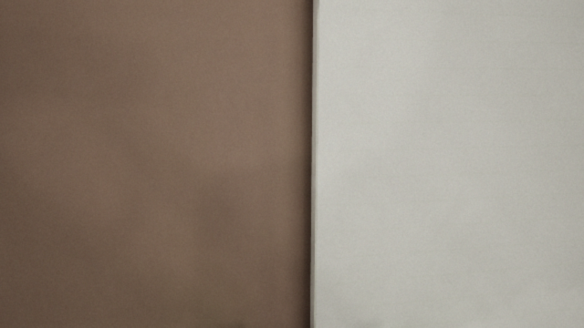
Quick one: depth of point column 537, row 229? 16.4cm
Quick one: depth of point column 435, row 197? 15.4cm
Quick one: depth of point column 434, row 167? 15.3cm
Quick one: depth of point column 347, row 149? 14.6cm
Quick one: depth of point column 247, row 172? 14.9cm
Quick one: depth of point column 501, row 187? 15.9cm
